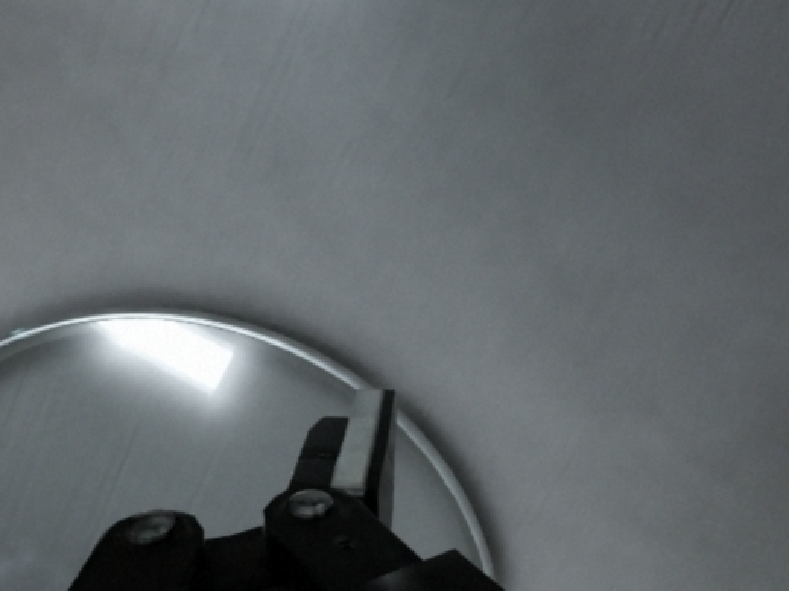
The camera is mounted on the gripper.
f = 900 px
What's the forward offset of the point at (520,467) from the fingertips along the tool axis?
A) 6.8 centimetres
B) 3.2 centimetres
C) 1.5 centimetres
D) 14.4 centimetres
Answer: D
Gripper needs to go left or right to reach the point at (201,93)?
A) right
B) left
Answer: B
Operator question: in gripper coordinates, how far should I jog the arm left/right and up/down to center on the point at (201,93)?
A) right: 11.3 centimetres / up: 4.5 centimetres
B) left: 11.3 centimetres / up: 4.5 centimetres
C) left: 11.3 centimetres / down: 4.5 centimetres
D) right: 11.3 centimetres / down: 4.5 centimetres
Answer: B
